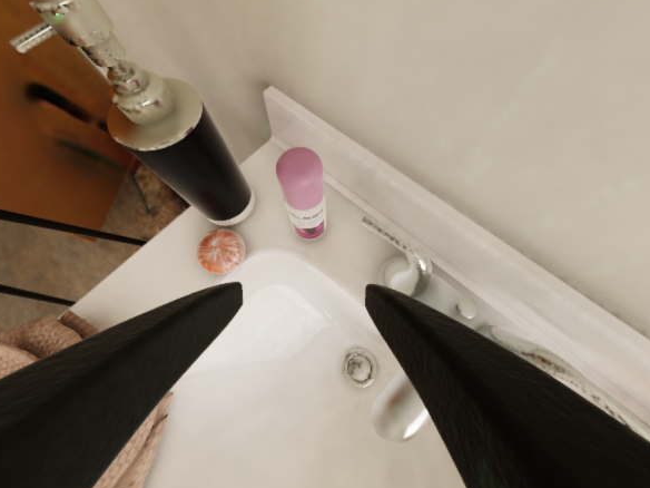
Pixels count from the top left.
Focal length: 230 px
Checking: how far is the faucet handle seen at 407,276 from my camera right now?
20.0 centimeters
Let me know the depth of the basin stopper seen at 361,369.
34.1 centimeters
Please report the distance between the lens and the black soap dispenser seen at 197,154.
17.4 centimeters
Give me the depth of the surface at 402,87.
16.6 centimeters
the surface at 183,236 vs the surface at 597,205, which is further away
the surface at 183,236
